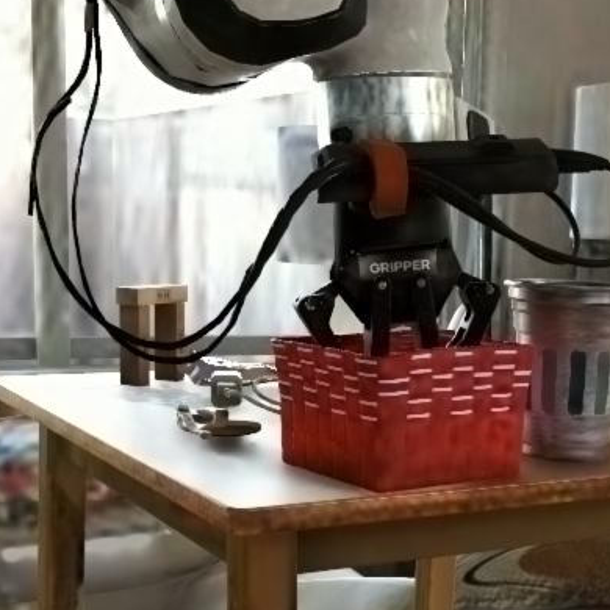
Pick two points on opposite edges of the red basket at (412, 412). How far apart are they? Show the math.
Actual size ≈ 16.2 cm
Edges: (280, 418), (525, 402)
Apparent size = √((525 - 280)² + (418 - 402)²) = 246 px
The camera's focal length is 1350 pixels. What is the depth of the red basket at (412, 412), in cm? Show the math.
Distance from the camera = focal length · actual size / apparent size = 1350 · 16.2 / 246 = 88.9 cm
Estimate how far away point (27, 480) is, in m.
2.25
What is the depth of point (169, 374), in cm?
128.1
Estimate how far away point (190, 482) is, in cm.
83.1
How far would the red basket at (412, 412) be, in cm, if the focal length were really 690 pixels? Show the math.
Distance from the camera = focal length · actual size / apparent size = 690 · 16.2 / 246 = 45.4 cm
